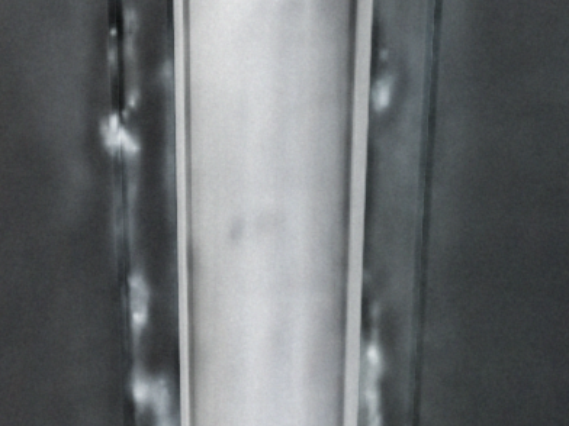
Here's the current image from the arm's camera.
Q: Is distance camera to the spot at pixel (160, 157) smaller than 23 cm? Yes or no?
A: yes
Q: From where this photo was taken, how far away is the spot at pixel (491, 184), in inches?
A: 3.8
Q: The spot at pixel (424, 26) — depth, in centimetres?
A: 9.4
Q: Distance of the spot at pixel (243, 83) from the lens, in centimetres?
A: 10.8
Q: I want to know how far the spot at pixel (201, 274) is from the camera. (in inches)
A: 4.5
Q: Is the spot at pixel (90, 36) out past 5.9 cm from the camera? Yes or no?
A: yes
